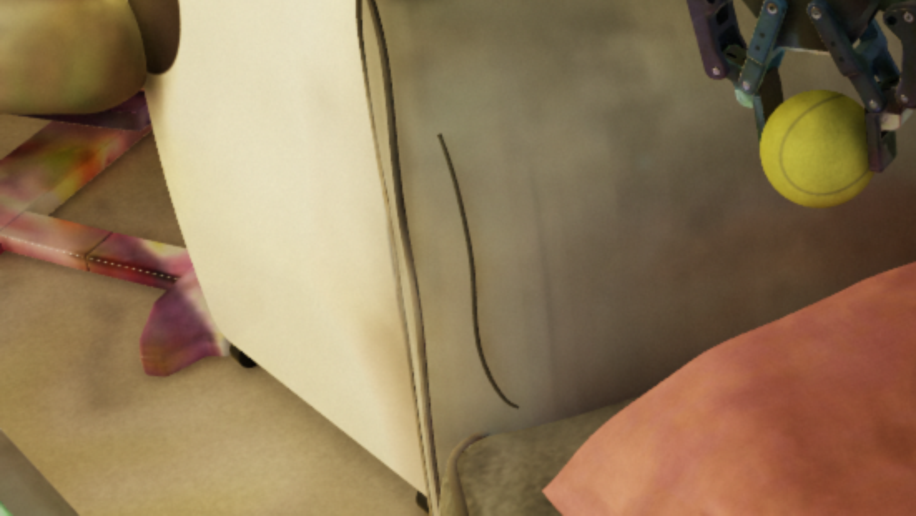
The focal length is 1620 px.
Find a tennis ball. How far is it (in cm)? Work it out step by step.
Location: (800, 152)
Edge pixels: (805, 91), (823, 207)
Size in pixels = √((823 − 805)² + (207 − 91)²) = 117 px
Real size ≈ 6.4 cm
Distance = focal length × real size ÷ size in pixels = 1620 × 6.4 ÷ 117 = 88.6 cm
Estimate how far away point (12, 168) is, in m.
2.26
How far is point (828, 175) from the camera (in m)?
0.86
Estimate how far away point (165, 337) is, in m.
1.89
